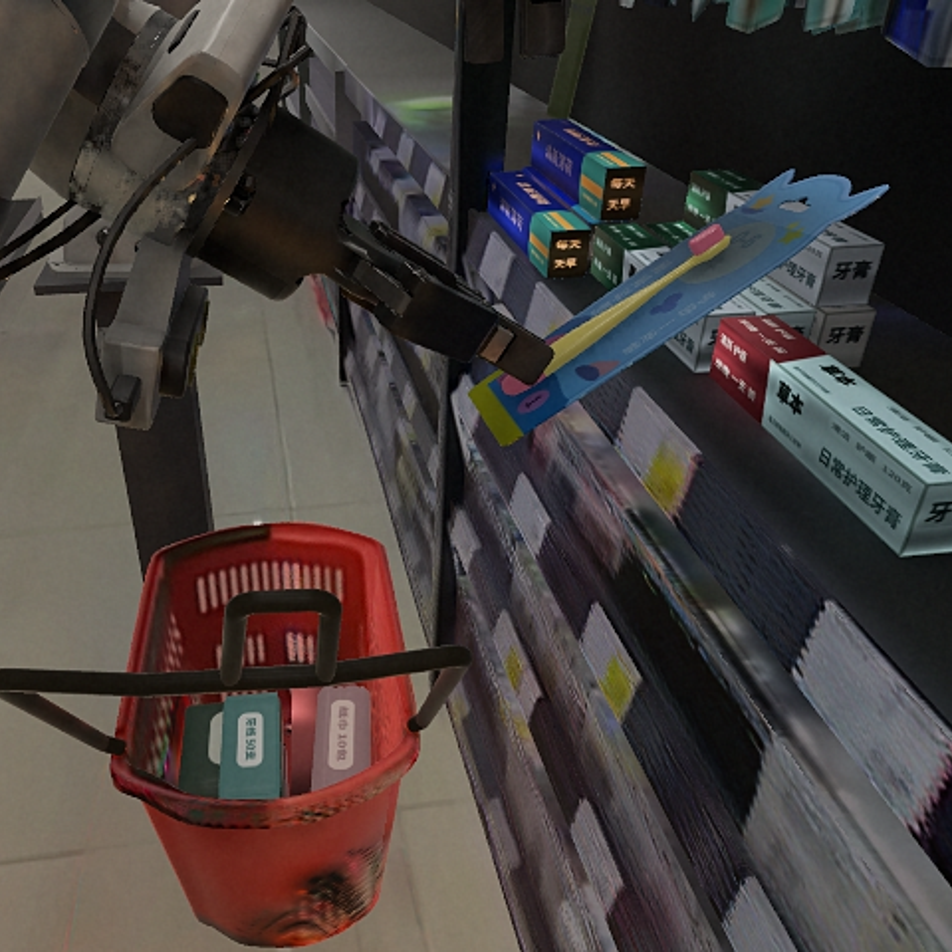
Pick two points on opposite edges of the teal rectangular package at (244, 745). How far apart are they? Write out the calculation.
Real size ≈ 7.1 cm
Edges: (222, 745), (279, 745)
Size in pixels = 279 - 222 = 57 px
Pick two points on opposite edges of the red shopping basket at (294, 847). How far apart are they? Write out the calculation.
Real size ≈ 44.4 cm
Edges: (145, 575), (390, 841)
Size in pixels = √((390 - 145)² + (841 - 575)²) = 362 px
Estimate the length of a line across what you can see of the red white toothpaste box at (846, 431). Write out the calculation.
Real size ≈ 6.4 cm
Edges: (815, 475), (877, 389)
Size in pixels = √((877 - 815)² + (475 - 389)²) = 106 px
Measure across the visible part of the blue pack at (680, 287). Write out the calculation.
Real size ≈ 20.3 cm
Edges: (484, 420), (844, 177)
Size in pixels = √((844 - 484)² + (420 - 177)²) = 434 px
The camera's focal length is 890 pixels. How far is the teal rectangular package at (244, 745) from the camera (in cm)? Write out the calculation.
Distance from the camera = focal length × real size / size in pixels = 890 × 7.1 / 57 = 110.9 cm
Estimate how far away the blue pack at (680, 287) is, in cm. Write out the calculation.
Distance from the camera = focal length × real size / size in pixels = 890 × 20.3 / 434 = 41.6 cm
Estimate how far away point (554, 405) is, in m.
0.421
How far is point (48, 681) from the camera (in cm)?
63.8
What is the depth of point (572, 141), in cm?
91.6
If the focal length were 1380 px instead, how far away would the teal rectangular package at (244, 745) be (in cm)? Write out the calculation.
Distance from the camera = focal length × real size / size in pixels = 1380 × 7.1 / 57 = 171.9 cm
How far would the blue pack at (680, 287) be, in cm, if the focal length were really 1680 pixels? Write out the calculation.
Distance from the camera = focal length × real size / size in pixels = 1680 × 20.3 / 434 = 78.6 cm
